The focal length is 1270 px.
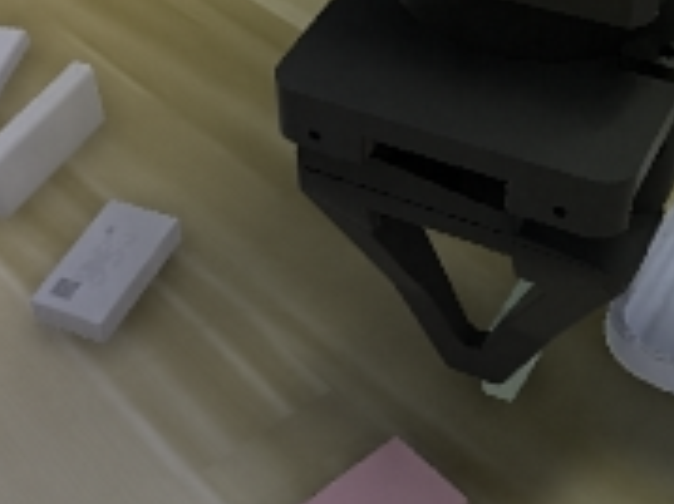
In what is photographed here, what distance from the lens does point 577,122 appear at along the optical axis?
0.215 metres

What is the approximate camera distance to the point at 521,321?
27.1 centimetres

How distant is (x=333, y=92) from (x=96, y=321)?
0.134 meters

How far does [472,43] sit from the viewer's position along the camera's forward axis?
228mm

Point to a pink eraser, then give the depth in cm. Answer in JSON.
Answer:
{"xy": [401, 487], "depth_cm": 29.3}

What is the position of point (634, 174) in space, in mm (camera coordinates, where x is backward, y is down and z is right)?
(-207, -12, 46)

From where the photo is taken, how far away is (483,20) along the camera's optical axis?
0.732 ft

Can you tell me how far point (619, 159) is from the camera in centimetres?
20.9

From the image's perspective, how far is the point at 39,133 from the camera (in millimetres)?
374

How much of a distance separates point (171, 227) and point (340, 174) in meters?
0.120

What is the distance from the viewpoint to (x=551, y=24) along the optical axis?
22.0 cm

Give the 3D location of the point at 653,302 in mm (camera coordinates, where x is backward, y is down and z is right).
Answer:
(-308, 12, 72)

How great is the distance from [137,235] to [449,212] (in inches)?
5.44

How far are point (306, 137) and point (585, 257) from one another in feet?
0.177

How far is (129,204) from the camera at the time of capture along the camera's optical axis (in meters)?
0.363
